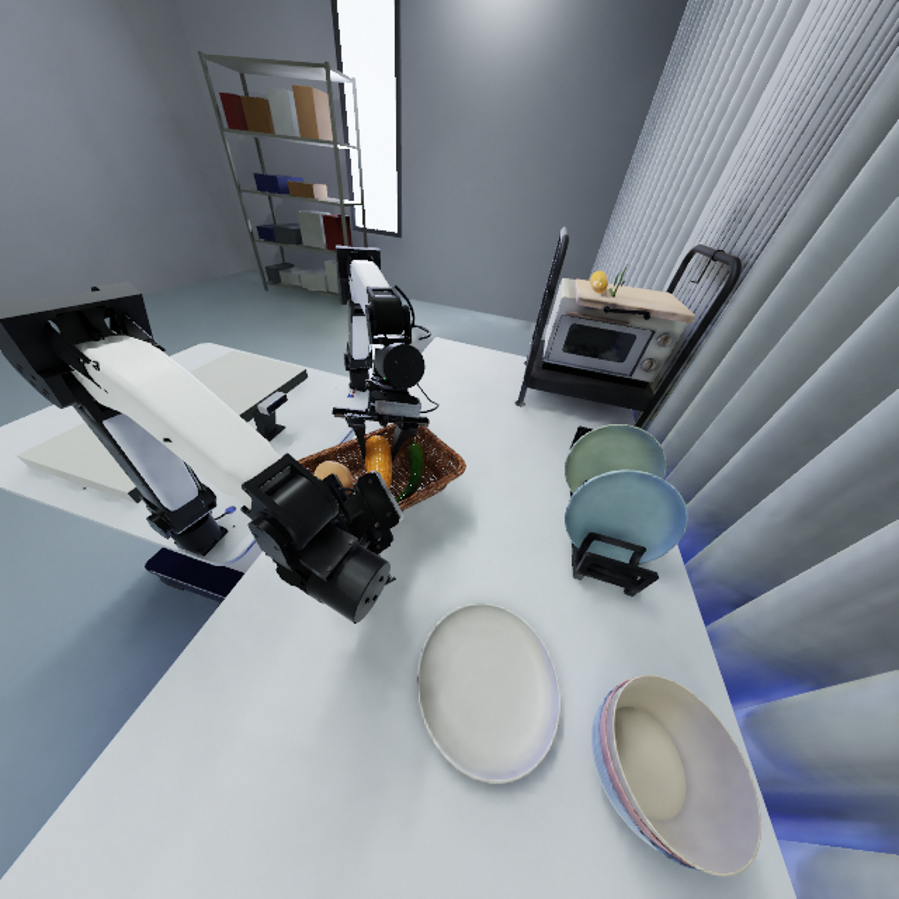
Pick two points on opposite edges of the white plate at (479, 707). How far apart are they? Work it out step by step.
True span ~ 19.2 cm
Edge pixels: (417, 693), (560, 693)
Span in pixels = 560 - 417 = 143 px
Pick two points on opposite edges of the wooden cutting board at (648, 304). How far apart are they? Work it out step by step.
True span ~ 27.7 cm
Edge pixels: (576, 293), (691, 311)
Span in pixels = sqrt((691 - 576)**2 + (311 - 293)**2) = 116 px
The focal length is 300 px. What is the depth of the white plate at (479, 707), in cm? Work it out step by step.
Distance from the camera = focal length * true span / span in pixels = 300 * 19.2 / 143 = 40.3 cm
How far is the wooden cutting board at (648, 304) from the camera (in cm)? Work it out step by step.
Distance from the camera = focal length * true span / span in pixels = 300 * 27.7 / 116 = 71.6 cm
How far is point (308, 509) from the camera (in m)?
0.26
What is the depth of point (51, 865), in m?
0.29
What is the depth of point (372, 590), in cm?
29.5
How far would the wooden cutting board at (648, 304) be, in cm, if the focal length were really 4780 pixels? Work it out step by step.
Distance from the camera = focal length * true span / span in pixels = 4780 * 27.7 / 116 = 1141.4 cm
